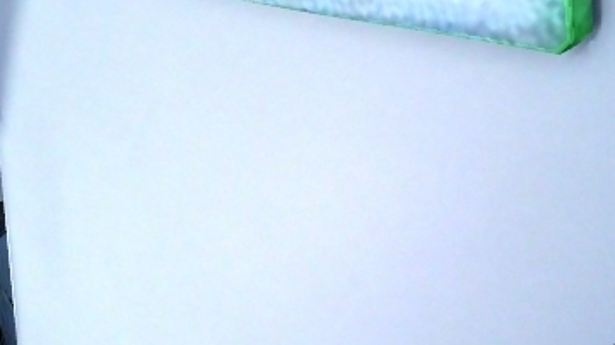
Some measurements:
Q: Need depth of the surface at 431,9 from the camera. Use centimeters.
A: 29 cm
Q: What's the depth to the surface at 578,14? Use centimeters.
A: 26 cm
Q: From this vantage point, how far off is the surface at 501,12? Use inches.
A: 11 in
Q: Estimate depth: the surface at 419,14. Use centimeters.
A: 30 cm
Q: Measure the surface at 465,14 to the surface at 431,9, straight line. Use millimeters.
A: 14 mm
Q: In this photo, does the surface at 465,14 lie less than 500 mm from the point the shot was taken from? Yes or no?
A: Yes
